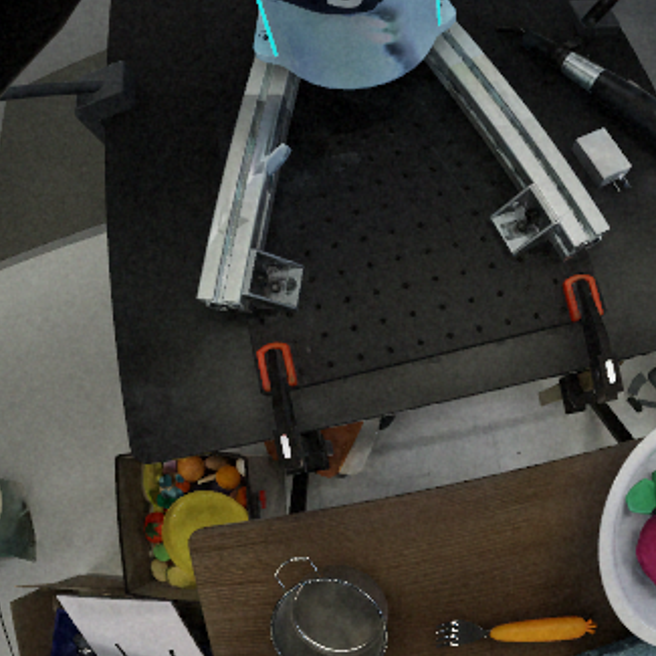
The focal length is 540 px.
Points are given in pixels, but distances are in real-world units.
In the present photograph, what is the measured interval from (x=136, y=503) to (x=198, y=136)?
756 mm

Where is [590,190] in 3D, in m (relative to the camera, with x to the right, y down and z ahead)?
(0.245, -0.134, 0.458)

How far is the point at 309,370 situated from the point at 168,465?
2.435 ft

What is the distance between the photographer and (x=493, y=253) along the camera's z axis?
44.7 centimetres

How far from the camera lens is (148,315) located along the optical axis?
1.639ft

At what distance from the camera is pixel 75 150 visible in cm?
144.8

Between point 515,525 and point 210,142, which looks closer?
point 515,525

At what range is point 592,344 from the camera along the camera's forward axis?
406mm

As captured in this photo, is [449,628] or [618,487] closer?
[618,487]

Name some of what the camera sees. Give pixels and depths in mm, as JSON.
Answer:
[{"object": "metal pot", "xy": [315, 618], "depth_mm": 444}, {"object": "fork", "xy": [505, 630], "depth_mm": 403}, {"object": "black cylinder", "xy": [588, 77], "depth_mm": 456}]

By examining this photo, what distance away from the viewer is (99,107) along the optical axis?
540 millimetres

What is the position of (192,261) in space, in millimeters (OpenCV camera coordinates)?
(-129, -64, 504)

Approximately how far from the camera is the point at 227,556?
0.470 metres

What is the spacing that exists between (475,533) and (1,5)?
48.4 cm

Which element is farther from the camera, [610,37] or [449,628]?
[610,37]

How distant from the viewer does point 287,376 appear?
17.51 inches

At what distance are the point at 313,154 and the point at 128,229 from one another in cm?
20.2

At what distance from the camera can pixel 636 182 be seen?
17.83 inches
